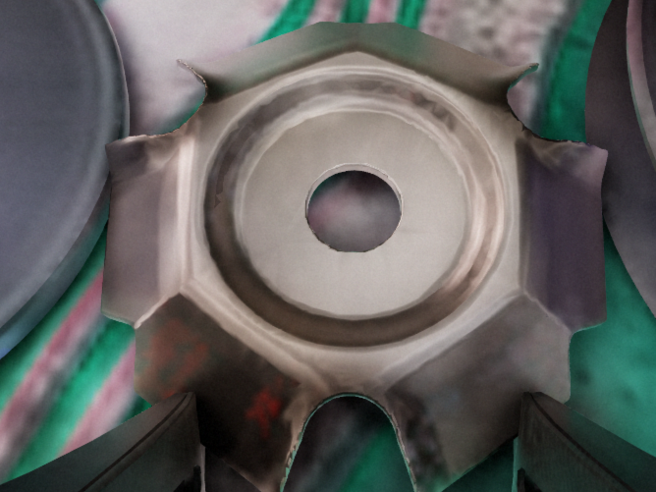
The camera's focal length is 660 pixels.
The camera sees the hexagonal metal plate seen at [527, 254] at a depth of 99 mm.
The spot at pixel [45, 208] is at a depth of 114 mm.
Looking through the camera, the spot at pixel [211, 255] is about 100 mm away.
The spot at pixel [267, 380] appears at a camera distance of 96 mm.
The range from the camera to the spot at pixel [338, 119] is 112 mm.
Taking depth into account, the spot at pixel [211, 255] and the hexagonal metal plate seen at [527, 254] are 48 mm apart.
